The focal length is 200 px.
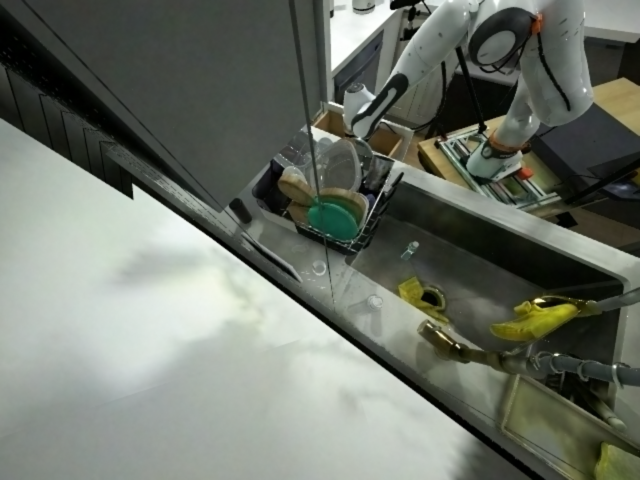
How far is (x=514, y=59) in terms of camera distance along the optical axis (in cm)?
143.4

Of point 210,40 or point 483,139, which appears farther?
point 483,139

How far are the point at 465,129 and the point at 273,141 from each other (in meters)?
1.216

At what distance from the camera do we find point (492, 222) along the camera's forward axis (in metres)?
0.671

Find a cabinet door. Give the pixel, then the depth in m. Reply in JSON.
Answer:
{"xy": [323, 67], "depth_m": 0.353}

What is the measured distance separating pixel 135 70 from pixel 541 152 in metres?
1.423

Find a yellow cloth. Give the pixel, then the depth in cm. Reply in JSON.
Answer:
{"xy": [543, 319], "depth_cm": 36.1}

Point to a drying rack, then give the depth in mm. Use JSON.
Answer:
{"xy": [363, 237], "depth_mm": 671}

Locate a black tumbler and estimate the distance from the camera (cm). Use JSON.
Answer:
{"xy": [242, 212], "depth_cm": 66.8}

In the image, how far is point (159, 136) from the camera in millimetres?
212

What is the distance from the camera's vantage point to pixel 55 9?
0.429 feet

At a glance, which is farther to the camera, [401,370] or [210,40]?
[401,370]

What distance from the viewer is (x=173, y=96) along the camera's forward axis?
204mm

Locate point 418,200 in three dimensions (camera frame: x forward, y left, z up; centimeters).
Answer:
(79.2, -39.8, 15.9)

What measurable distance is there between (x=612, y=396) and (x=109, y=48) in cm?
105.5

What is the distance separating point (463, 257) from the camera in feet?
2.797

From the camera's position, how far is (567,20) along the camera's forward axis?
0.442 metres

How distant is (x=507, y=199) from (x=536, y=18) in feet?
2.049

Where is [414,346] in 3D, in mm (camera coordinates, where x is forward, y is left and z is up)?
(535, -258, -290)

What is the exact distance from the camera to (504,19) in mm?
427

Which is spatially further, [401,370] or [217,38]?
[401,370]
